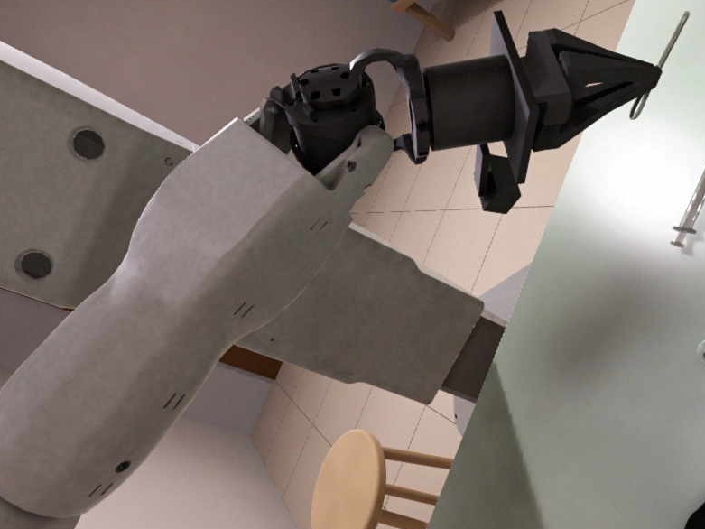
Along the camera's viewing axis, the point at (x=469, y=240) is two thousand one hundred eight millimetres out.
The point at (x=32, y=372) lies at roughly three hundred thirty-one millimetres from the camera.
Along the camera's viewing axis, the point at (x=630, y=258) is four hundred ninety-seven millimetres out.
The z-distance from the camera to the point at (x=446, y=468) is one thousand four hundred thirty-five millimetres.
